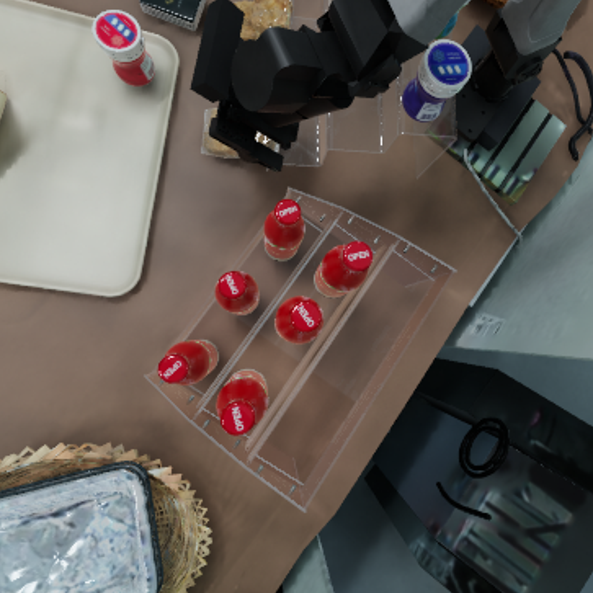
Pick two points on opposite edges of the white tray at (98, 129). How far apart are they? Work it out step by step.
Real size ≈ 38.1 cm
Edge pixels: (16, 284), (83, 15)
Size in pixels = √((83 − 16)² + (284 − 15)²) = 277 px
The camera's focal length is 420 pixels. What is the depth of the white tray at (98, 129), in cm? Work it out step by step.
Distance = focal length × real size ÷ size in pixels = 420 × 38.1 ÷ 277 = 57.8 cm
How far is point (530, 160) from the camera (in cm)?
71.6
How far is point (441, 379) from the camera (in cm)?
116.5
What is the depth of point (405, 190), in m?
0.681
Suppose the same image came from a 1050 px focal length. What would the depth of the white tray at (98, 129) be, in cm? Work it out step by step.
Distance = focal length × real size ÷ size in pixels = 1050 × 38.1 ÷ 277 = 144.4 cm
